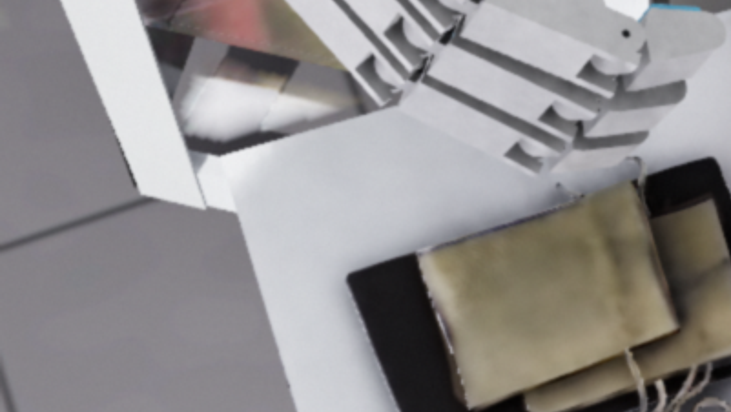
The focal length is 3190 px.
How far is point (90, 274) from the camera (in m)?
2.214
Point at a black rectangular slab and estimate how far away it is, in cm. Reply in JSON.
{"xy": [423, 391], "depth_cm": 117.4}
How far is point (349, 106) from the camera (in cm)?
225.8
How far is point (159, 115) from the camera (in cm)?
211.0
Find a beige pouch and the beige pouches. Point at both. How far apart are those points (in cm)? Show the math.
Beige pouch: pixel (691, 232), depth ~ 118.7 cm
Beige pouches: pixel (524, 283), depth ~ 117.6 cm
Gap in the image plane ~ 6.5 cm
Depth gap = 118.7 - 117.6 = 1.1 cm
Straight-line distance = sqrt(gap in the image plane**2 + depth gap**2) = sqrt(6.5**2 + 1.1**2) = 6.6 cm
